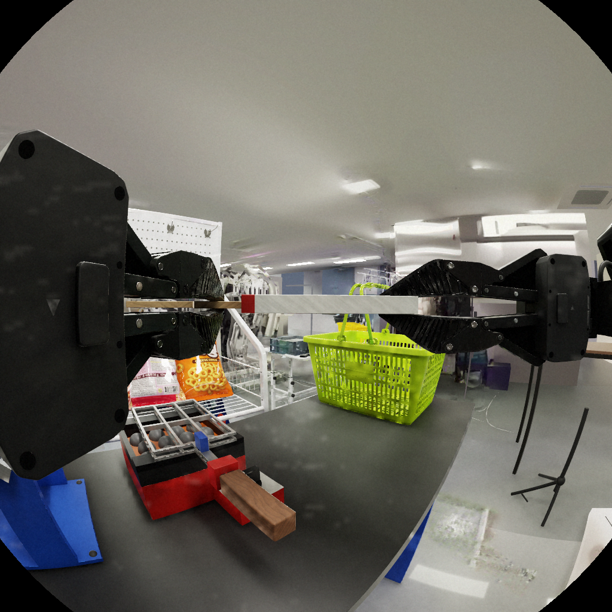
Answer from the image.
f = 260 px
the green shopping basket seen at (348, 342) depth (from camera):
23.5 inches.
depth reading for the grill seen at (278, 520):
5.9 inches.
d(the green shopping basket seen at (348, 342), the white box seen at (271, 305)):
17.9 inches.
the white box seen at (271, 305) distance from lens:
6.6 inches.
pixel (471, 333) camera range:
6.4 inches.
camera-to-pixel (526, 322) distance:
5.8 inches.
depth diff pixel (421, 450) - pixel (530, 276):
10.2 inches.
